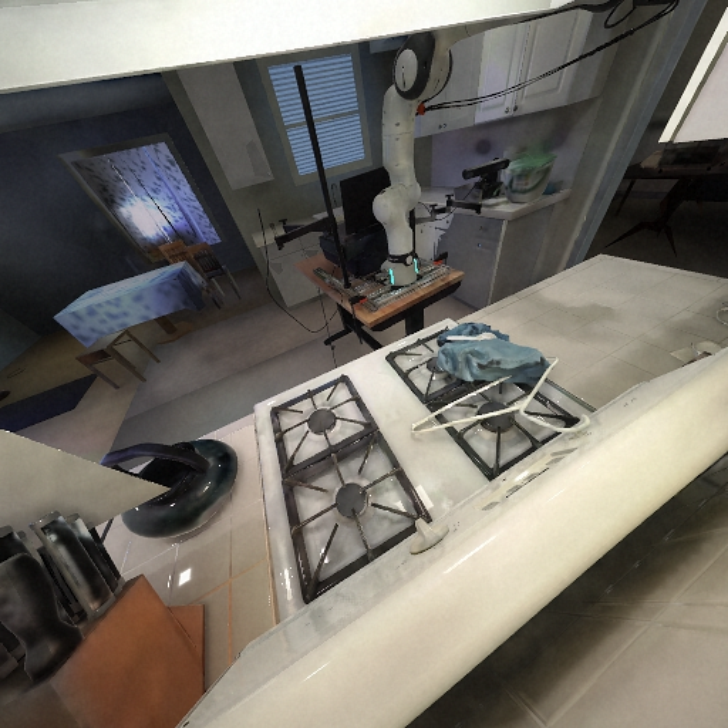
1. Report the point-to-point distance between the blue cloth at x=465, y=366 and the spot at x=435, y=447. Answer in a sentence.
The spot at x=435, y=447 lies at a distance from the blue cloth at x=465, y=366 of about 22.0 centimetres.
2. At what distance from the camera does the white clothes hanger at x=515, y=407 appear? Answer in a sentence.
The distance between the camera and the white clothes hanger at x=515, y=407 comes out to 44.7 centimetres.
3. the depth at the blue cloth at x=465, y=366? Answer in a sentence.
The estimated depth of the blue cloth at x=465, y=366 from the camera is 58.5 centimetres.
